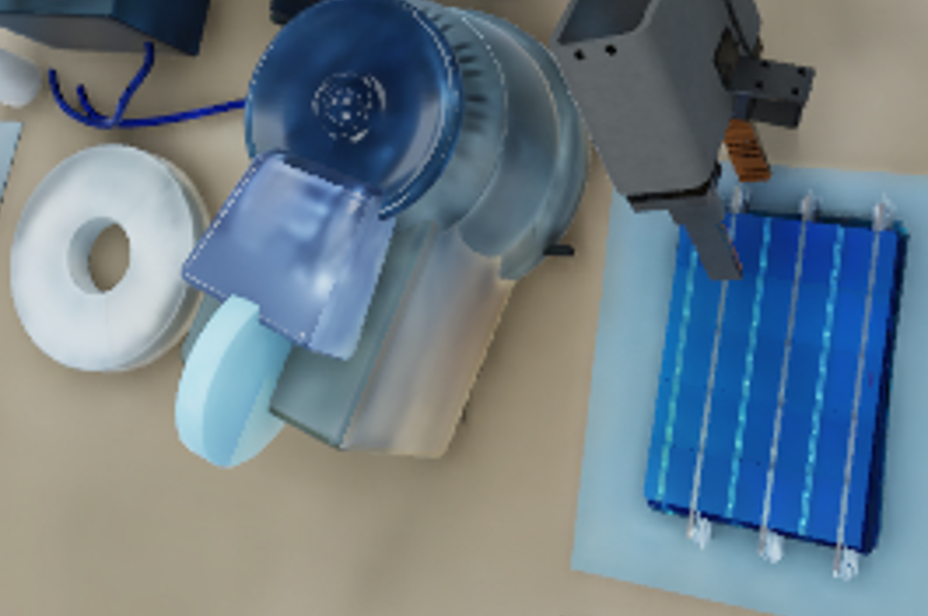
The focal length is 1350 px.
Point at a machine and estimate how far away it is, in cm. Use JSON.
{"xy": [435, 166], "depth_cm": 67.7}
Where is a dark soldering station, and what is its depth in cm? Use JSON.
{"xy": [169, 5], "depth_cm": 90.6}
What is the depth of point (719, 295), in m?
0.727
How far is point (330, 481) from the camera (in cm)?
83.1
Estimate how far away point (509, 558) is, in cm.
76.9
